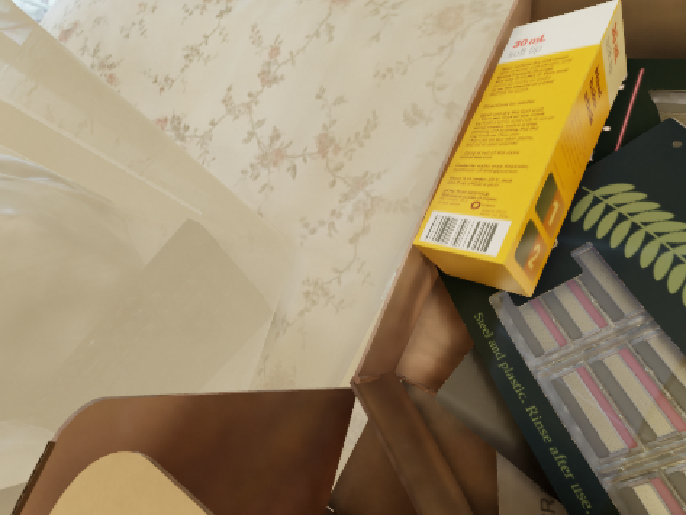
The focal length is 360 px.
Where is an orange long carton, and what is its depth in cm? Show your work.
Pixel: (548, 137)
Edge pixels: (468, 279), (584, 8)
Span in pixels = sqrt((584 - 468)^2 + (279 - 8)^2) = 295 px
True span ≈ 13.9 cm
Distance from the camera = focal length * true span / span in pixels = 360 * 13.9 / 295 = 17.0 cm
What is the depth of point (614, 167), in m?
0.181
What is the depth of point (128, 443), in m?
0.113
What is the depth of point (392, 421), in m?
0.197
